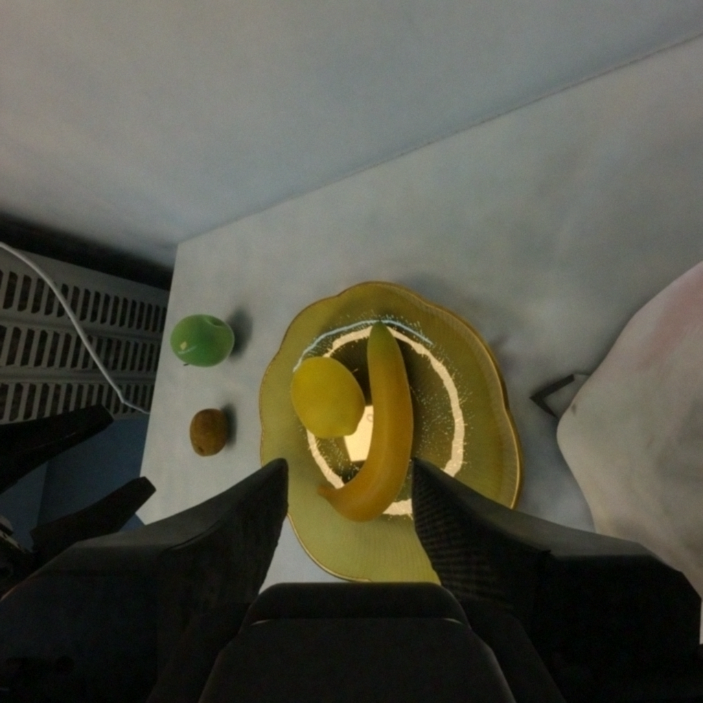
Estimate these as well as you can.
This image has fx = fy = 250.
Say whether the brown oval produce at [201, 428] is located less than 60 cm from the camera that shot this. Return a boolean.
True

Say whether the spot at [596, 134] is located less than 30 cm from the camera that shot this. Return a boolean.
True

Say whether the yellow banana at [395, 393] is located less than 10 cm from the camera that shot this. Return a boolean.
False

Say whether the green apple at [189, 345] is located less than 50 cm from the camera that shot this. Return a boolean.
True

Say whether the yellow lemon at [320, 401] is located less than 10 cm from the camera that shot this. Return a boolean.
False

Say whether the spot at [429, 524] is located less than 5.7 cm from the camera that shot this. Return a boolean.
False

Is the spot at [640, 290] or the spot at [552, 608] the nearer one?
The spot at [552, 608]

